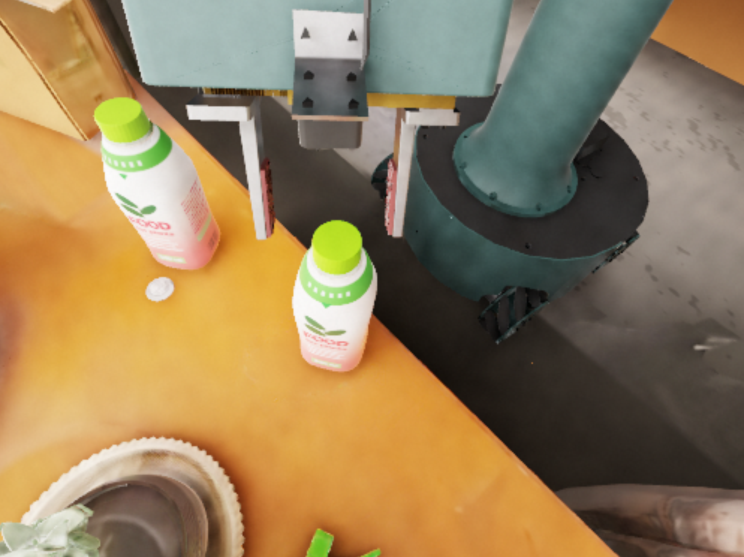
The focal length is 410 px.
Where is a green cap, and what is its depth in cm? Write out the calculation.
Location: (327, 243)
Endpoints: (336, 220), (336, 275)
Size in pixels = 275 - 220 = 55 px
Physical size ≈ 3.4 cm
Distance from the camera = focal length * physical size / size in pixels = 410 * 3.4 / 55 = 25.3 cm
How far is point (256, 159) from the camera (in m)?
0.198
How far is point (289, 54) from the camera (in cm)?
16.5
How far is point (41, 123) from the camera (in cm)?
51.0
